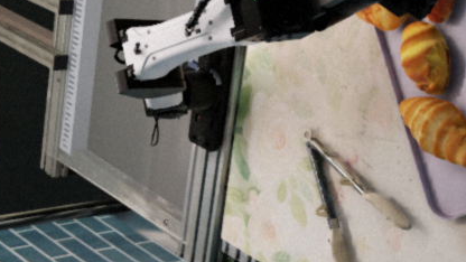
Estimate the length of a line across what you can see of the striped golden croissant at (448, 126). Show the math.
True span: about 6.9 cm
Endpoints: (420, 146), (464, 116)
Span in the image = sqrt((464 - 420)^2 + (146 - 116)^2) = 53 px
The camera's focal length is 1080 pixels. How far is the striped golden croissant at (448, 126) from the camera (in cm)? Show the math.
Depth = focal length * true span / span in the image = 1080 * 6.9 / 53 = 140.6 cm
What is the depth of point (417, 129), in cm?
140.2
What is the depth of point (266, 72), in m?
1.68
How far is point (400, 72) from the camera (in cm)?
147.5
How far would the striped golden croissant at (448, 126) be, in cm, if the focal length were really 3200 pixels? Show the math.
Depth = focal length * true span / span in the image = 3200 * 6.9 / 53 = 416.6 cm
